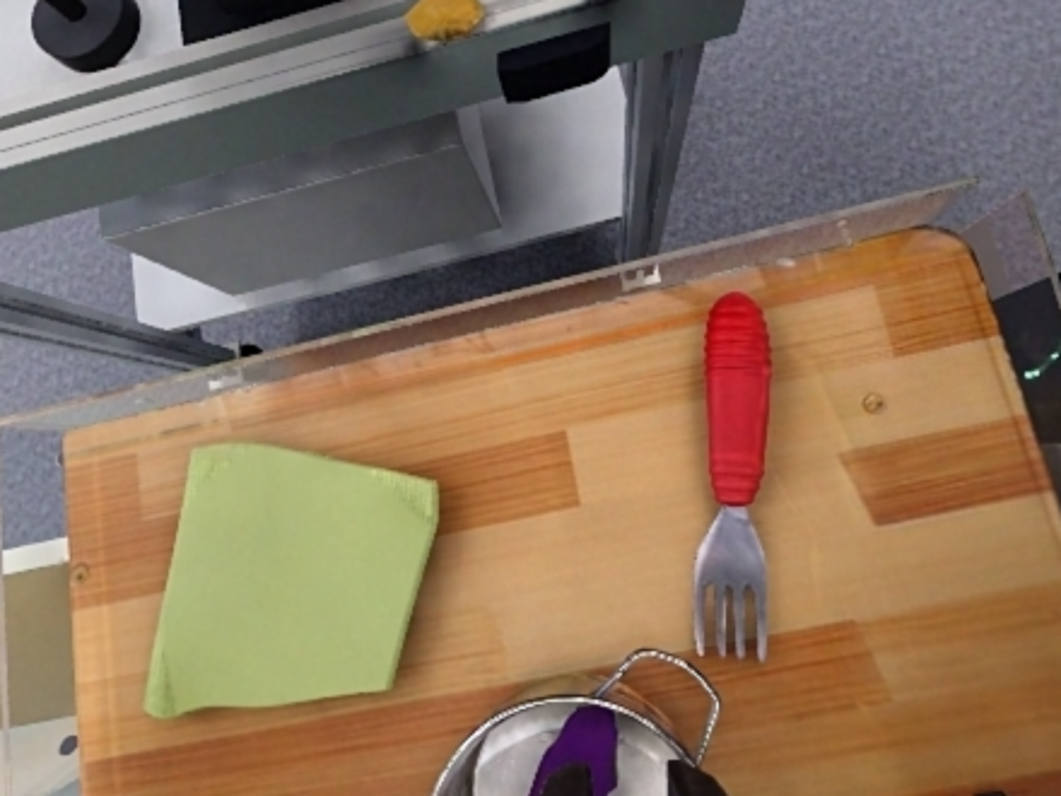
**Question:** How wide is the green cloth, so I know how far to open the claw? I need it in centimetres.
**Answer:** approximately 9.8 cm

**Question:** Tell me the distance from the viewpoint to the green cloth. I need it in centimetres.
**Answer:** approximately 18.0 cm

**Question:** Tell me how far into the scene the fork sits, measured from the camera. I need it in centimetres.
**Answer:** approximately 16.7 cm

